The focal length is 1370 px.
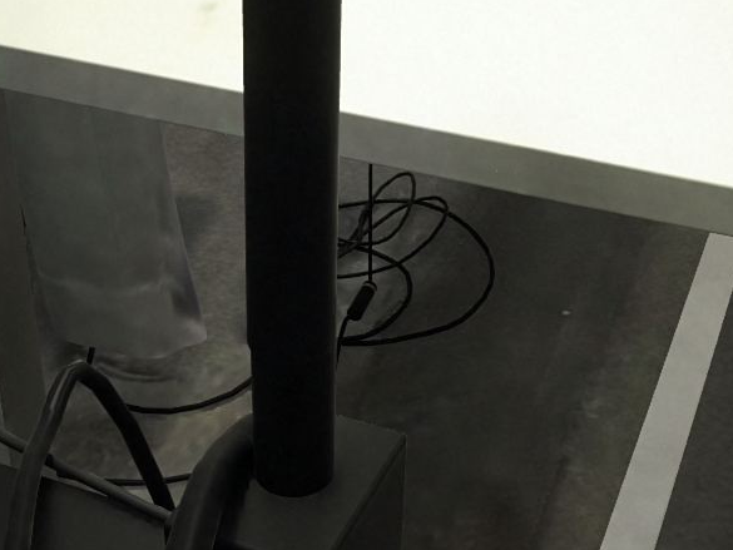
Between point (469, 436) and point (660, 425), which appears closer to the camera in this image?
point (660, 425)

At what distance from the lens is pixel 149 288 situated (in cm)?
147.4

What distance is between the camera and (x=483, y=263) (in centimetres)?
189.1

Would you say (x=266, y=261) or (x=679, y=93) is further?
(x=679, y=93)

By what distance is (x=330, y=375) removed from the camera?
385 millimetres

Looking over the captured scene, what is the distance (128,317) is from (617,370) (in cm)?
60.9

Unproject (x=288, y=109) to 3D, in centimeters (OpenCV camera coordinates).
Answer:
(-1.9, -4.0, 33.3)

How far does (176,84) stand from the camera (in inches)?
26.40

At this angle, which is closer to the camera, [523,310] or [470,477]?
[470,477]

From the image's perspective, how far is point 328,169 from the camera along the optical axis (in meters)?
0.347

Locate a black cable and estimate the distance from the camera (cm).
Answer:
(194,538), 34.9 cm

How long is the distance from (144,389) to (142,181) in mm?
328

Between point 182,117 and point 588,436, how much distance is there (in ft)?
3.308

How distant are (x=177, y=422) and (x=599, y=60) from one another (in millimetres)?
998

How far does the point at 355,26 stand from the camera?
727mm

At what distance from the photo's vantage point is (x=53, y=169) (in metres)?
1.368

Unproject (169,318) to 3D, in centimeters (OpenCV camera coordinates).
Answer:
(-21.4, 4.8, 151.8)

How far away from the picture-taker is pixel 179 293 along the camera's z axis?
1522mm
